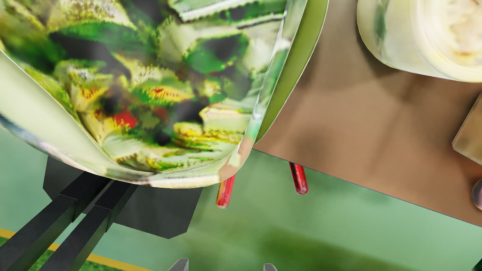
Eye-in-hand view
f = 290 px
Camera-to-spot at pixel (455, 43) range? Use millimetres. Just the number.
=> 137
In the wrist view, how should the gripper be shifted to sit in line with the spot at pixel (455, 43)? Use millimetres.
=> 107 right / 77 up
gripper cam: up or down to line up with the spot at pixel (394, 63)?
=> up
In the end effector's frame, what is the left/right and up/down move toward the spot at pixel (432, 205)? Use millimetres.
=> 160 right / 50 down
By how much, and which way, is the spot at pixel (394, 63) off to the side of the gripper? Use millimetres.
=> 93 right
